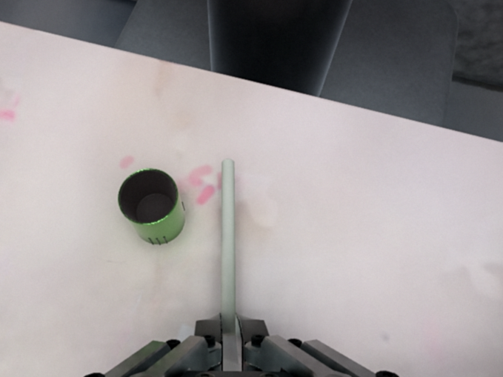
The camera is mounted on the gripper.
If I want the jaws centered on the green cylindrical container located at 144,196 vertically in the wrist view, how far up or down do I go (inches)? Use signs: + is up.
2.4
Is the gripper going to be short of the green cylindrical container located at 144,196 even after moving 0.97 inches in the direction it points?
Yep.
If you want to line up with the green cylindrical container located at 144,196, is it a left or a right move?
left
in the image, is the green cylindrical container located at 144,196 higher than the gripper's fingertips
Yep.
